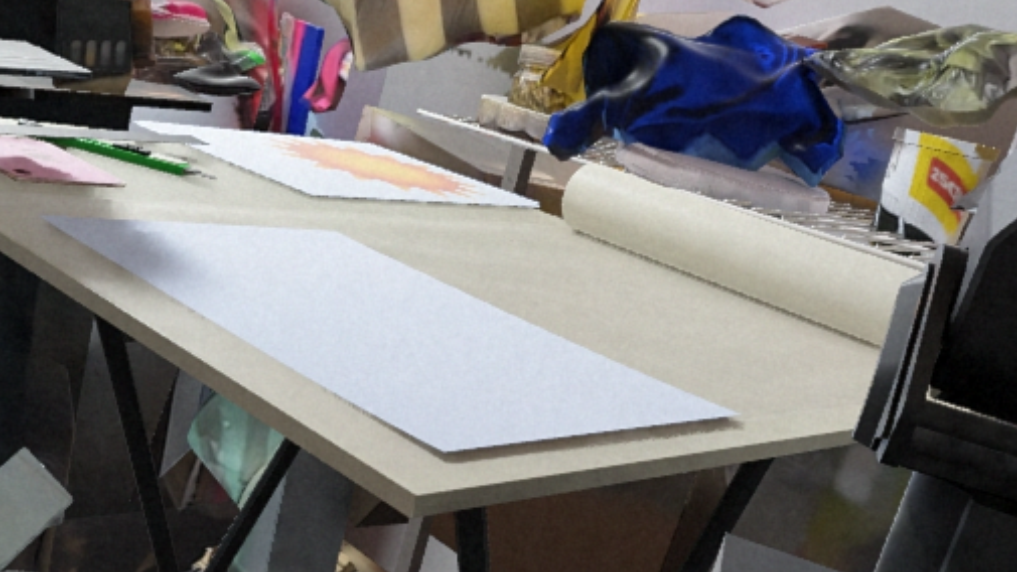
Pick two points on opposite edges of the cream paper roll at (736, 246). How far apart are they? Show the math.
Physical span: about 5.6 cm
Endpoints: (724, 285), (747, 215)
Span in pixels = sqrt((747 - 724)^2 + (285 - 215)^2) = 74 px
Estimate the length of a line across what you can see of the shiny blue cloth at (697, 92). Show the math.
Physical span: about 22.0 cm
Endpoints: (584, 80), (829, 106)
Span in pixels = sqrt((829 - 584)^2 + (106 - 80)^2) = 246 px
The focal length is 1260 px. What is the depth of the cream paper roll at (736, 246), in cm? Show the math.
Distance from the camera = focal length * physical span / span in pixels = 1260 * 5.6 / 74 = 95.4 cm
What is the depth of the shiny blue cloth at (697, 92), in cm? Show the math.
Distance from the camera = focal length * physical span / span in pixels = 1260 * 22.0 / 246 = 112.7 cm
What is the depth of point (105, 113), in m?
1.623
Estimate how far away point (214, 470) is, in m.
1.410
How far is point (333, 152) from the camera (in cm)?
116.5
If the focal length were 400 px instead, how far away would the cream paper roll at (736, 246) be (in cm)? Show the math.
Distance from the camera = focal length * physical span / span in pixels = 400 * 5.6 / 74 = 30.3 cm
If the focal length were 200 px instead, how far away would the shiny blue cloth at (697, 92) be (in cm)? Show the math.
Distance from the camera = focal length * physical span / span in pixels = 200 * 22.0 / 246 = 17.9 cm
